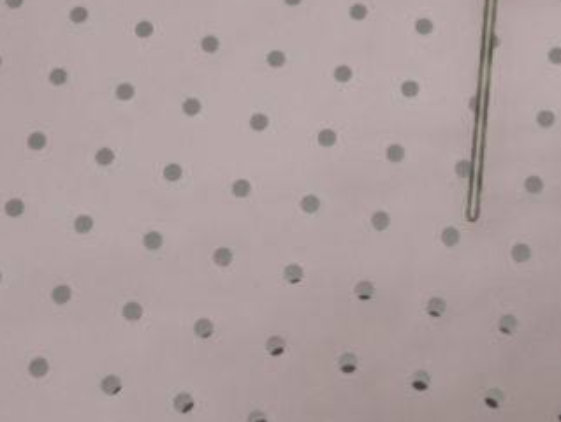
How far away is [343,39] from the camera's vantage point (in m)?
0.186

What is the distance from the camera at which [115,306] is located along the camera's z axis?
6.95 inches

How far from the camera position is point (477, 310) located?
0.173 metres

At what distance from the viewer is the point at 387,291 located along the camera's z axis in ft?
0.573

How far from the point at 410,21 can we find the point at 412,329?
0.045m

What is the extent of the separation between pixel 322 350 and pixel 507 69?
0.156 ft

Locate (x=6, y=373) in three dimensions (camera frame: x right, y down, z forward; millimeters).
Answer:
(-35, 21, 175)

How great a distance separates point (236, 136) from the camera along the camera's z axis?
0.599ft

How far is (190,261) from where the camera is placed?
0.583ft

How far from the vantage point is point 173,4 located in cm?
18.9

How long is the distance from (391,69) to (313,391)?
0.046m

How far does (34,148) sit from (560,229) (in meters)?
0.074

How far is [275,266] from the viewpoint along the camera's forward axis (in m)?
0.177

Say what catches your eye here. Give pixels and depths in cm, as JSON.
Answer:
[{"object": "steel pin", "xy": [482, 97], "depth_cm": 18.0}]

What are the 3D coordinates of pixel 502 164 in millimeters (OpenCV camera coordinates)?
(31, -6, 179)
